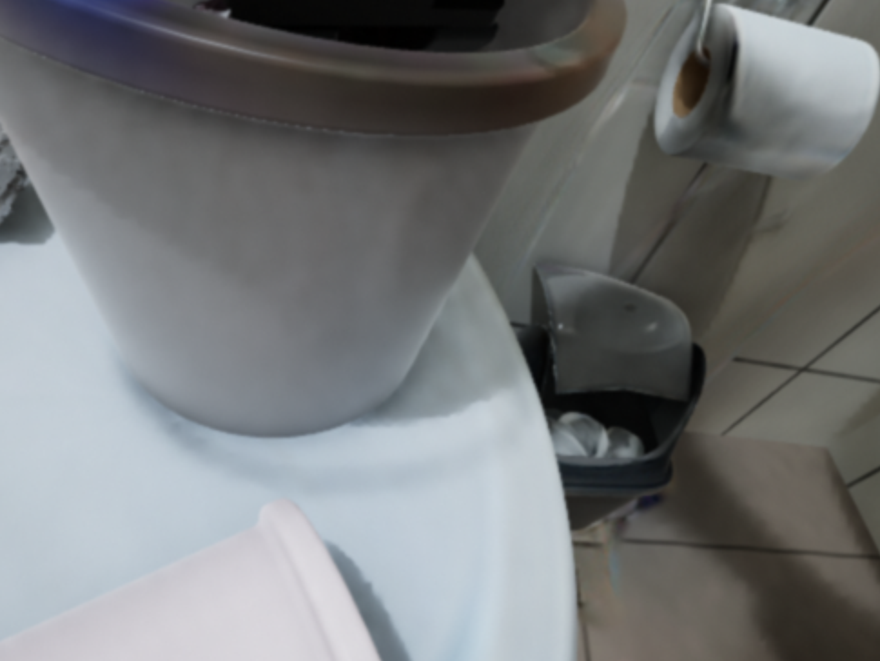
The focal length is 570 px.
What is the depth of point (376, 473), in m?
0.238
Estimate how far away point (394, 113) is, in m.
0.104
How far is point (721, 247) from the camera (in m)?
0.578
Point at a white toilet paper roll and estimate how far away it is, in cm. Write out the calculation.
Pixel: (772, 100)
Edge pixels: (664, 71), (868, 122)
Size in the image = √((868 − 664)² + (122 − 71)²) = 210 px
Actual size ≈ 13.4 cm
Distance = focal length × actual size ÷ size in the image = 570 × 13.4 ÷ 210 = 36.4 cm
